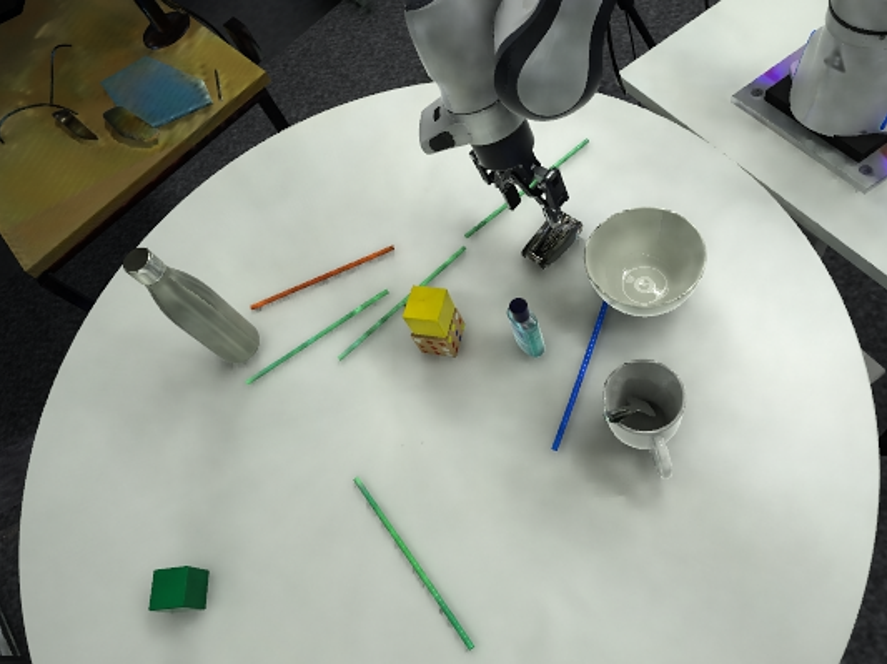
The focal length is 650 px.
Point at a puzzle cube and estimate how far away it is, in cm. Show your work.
Location: (451, 338)
Endpoints: (421, 352), (464, 327)
Apparent size = sqrt((464 - 421)**2 + (352 - 327)**2) = 50 px
Physical size ~ 7.1 cm
Depth = focal length * physical size / apparent size = 650 * 7.1 / 50 = 92.3 cm
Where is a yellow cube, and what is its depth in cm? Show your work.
Location: (431, 305)
Endpoints: (425, 334), (432, 288)
Apparent size = sqrt((432 - 425)**2 + (334 - 288)**2) = 47 px
Physical size ~ 6.3 cm
Depth = focal length * physical size / apparent size = 650 * 6.3 / 47 = 87.1 cm
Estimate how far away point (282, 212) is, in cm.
112.4
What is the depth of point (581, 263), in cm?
94.1
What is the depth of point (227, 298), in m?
1.068
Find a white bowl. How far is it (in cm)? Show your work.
Location: (668, 263)
Endpoints: (604, 300), (685, 219)
Apparent size = sqrt((685 - 604)**2 + (300 - 219)**2) = 115 px
Physical size ~ 15.4 cm
Depth = focal length * physical size / apparent size = 650 * 15.4 / 115 = 87.0 cm
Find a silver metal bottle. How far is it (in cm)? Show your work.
Location: (212, 333)
Endpoints: (188, 333), (219, 295)
Apparent size = sqrt((219 - 188)**2 + (333 - 295)**2) = 49 px
Physical size ~ 6.6 cm
Depth = focal length * physical size / apparent size = 650 * 6.6 / 49 = 87.6 cm
